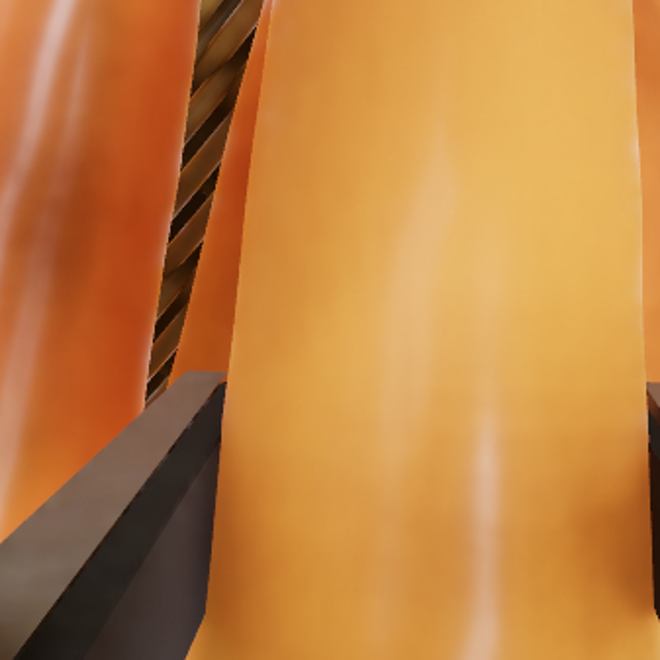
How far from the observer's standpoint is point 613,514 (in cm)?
5.8

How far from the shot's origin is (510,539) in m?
0.05

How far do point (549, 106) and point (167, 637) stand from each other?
4.7 cm

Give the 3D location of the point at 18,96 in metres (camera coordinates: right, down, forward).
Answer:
(-0.034, -0.026, 0.100)

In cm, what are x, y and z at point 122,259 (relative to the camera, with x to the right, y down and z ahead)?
(-2.6, -0.9, 11.0)

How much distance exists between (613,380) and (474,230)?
0.02m

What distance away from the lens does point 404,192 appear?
0.06 m

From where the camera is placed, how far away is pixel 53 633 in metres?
0.04

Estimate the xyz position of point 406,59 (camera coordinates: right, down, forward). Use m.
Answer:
(0.006, -0.019, 0.059)

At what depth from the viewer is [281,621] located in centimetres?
5.8

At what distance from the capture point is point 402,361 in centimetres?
5.6

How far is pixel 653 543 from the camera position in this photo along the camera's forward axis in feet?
0.21

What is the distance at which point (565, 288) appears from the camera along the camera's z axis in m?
0.06

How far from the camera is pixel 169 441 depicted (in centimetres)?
6.8
